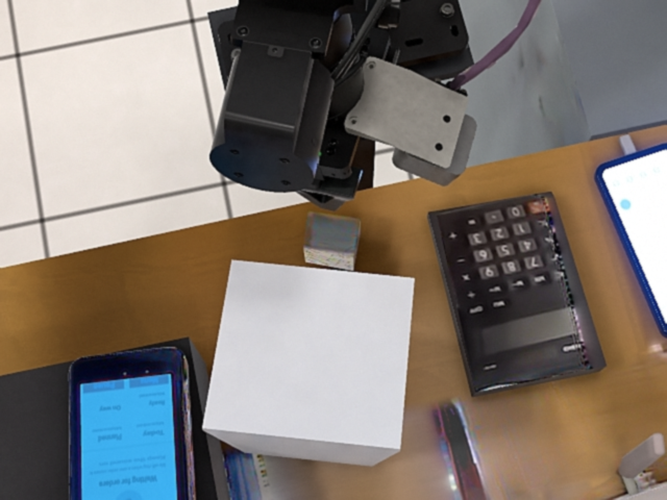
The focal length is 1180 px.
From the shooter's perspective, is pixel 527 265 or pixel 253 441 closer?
pixel 253 441

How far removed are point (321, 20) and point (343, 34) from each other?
0.050 m

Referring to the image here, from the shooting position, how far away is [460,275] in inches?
36.79

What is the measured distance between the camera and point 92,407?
806 mm

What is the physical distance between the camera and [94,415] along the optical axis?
2.636 feet

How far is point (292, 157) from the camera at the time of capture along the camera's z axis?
609 mm

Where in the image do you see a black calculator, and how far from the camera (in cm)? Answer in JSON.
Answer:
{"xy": [501, 327], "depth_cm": 92.1}

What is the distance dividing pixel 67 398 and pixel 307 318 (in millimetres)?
183

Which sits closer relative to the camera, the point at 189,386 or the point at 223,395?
the point at 223,395

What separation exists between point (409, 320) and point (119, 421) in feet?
0.681

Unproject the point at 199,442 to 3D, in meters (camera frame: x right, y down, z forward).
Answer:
(-0.093, 0.134, 0.825)

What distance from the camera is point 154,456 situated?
78.9 centimetres

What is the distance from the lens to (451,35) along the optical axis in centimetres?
97.1

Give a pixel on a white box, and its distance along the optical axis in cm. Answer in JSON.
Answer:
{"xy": [311, 394], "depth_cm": 77.5}

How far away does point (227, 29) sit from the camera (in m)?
0.976

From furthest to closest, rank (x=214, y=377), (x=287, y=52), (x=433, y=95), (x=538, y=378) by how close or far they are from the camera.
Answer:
(x=538, y=378)
(x=214, y=377)
(x=433, y=95)
(x=287, y=52)

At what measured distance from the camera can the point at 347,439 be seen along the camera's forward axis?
0.760 m

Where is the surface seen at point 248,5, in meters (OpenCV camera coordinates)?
(-0.044, -0.127, 0.614)

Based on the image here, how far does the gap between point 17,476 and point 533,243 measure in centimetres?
42.9
